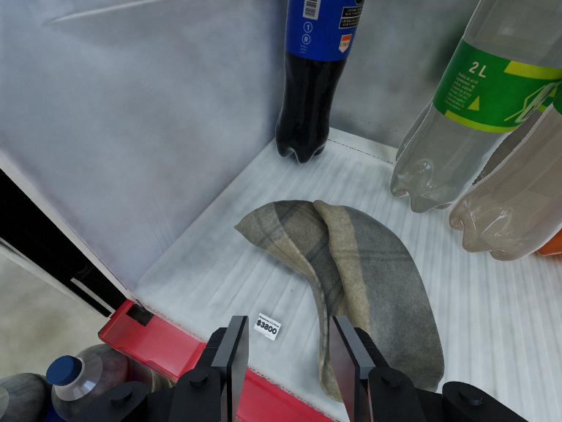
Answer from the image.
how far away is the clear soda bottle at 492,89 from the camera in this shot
230 mm

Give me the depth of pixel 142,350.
273 mm

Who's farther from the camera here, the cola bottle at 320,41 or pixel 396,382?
The cola bottle at 320,41

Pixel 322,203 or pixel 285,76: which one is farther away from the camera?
Pixel 285,76

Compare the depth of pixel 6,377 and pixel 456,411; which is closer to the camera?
Pixel 456,411

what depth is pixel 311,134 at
372 mm

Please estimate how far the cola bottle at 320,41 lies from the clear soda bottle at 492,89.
174 mm

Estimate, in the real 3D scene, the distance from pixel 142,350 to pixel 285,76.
369 mm

